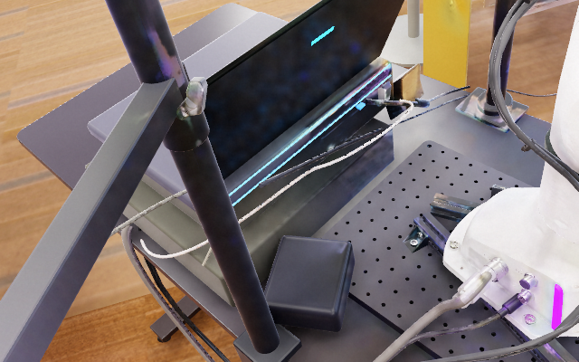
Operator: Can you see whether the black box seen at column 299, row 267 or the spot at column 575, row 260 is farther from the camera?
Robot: The black box seen at column 299, row 267 is further away.
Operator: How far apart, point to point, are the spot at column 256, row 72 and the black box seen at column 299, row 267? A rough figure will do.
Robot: It's about 28 cm.
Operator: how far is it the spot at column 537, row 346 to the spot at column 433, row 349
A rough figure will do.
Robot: Roughly 17 cm in a straight line.
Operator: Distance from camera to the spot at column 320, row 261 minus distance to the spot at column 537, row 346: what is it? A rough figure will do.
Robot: 21 cm more distance.
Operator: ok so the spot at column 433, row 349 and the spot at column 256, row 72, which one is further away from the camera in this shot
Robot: Probably the spot at column 433, row 349.
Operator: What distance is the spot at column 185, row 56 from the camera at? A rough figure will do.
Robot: That's 127 cm.
